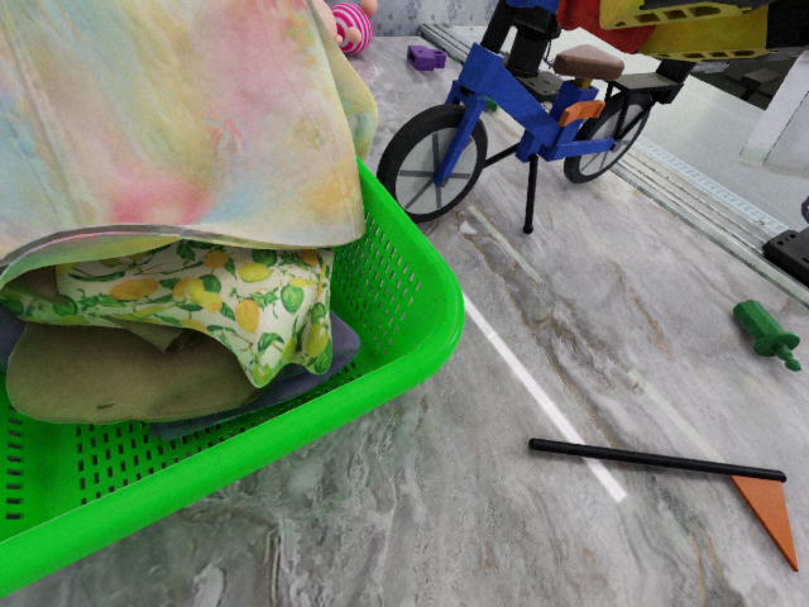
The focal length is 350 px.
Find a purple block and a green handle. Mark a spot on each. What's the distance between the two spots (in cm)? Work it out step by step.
Purple block: at (426, 61), depth ≈ 65.4 cm
Green handle: at (771, 339), depth ≈ 32.0 cm
Difference in the image plane ≈ 56.0 cm
Depth difference = 65.4 - 32.0 = 33.4 cm
Distance = sqrt(difference in the image plane^2 + depth difference^2) = sqrt(56.0^2 + 33.4^2) = 65.2 cm
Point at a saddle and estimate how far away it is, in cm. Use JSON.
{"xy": [585, 66], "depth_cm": 31.9}
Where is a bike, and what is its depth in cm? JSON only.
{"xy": [412, 176], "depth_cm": 32.6}
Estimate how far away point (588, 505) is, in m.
0.233
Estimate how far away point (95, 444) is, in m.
0.215
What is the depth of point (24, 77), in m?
0.166
